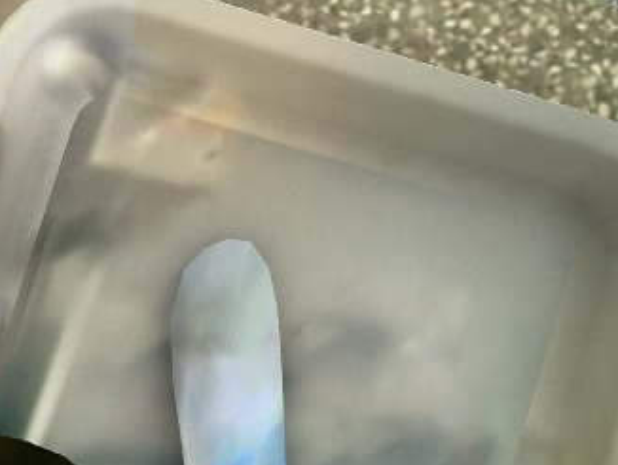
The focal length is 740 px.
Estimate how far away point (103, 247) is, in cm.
21.9
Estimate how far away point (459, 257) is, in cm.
21.8
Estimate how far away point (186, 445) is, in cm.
20.8
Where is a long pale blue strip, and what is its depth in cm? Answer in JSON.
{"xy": [247, 452], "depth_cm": 20.1}
